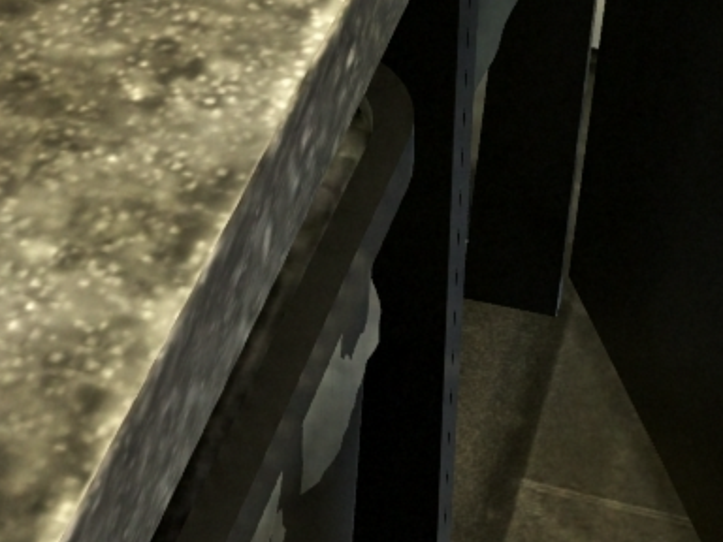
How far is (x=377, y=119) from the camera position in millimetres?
604

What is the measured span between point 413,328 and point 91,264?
1.717 feet

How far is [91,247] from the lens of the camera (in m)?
0.27

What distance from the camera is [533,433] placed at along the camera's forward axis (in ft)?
4.34

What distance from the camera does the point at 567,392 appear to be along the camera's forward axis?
4.448ft

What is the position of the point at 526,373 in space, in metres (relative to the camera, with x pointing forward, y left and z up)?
(1.373, -0.153, -0.095)

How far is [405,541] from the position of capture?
36.65 inches

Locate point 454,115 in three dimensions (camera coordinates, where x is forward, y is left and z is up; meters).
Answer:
(0.674, -0.042, 0.070)

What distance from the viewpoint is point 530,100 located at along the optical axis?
4.091ft

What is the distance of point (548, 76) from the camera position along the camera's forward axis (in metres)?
1.22

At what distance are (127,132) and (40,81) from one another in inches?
1.00

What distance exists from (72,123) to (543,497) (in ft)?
3.37

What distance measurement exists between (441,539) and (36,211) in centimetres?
69.5

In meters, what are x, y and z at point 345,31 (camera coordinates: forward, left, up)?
(0.326, 0.003, 0.053)

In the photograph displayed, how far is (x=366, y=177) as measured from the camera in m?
0.58

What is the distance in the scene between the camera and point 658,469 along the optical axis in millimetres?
1292

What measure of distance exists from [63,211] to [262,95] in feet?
0.16
